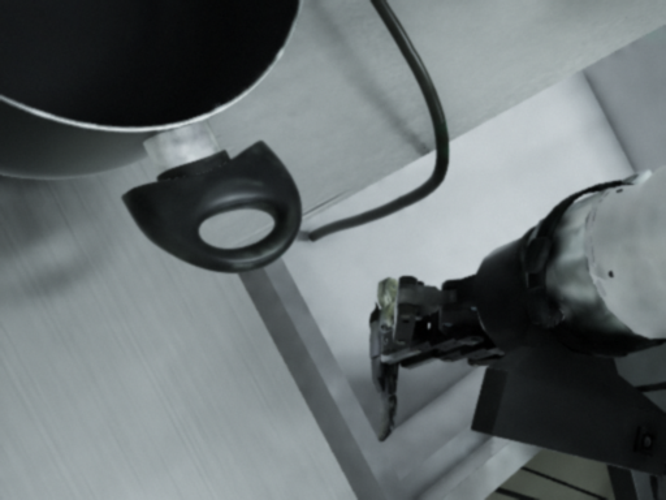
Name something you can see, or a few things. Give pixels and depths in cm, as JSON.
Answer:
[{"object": "black power cable", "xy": [392, 25], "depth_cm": 73.4}]

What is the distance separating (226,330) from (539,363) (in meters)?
0.171

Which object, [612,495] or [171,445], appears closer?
[171,445]

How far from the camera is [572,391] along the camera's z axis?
68.9 centimetres

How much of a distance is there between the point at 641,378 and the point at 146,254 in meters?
0.350

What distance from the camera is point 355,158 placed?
0.746 meters

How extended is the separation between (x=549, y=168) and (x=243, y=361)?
542 millimetres

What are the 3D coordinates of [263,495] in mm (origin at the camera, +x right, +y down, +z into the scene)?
(-36, 126, 646)

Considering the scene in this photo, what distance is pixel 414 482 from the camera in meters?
0.796

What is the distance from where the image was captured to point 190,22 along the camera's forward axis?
2.242 ft

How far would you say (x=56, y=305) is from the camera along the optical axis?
607mm

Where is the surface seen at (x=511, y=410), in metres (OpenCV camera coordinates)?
(0.095, 0.086, 0.668)

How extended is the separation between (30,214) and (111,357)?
80mm

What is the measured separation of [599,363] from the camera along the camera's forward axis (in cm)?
71.5

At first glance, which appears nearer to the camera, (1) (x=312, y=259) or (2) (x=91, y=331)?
(2) (x=91, y=331)

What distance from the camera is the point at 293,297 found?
2.557ft

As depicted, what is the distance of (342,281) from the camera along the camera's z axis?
0.954m

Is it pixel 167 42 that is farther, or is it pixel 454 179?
pixel 454 179
